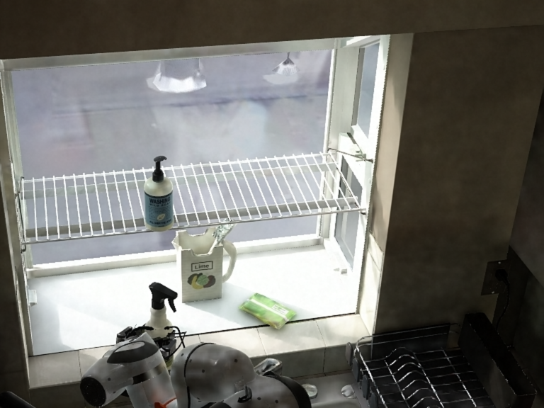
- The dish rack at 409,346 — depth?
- 2.50 m.
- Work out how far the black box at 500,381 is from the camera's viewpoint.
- 2.31 m.
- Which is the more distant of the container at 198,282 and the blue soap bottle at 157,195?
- The container.
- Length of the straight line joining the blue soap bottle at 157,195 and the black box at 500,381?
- 0.93 m.
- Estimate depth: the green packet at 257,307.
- 2.54 m.
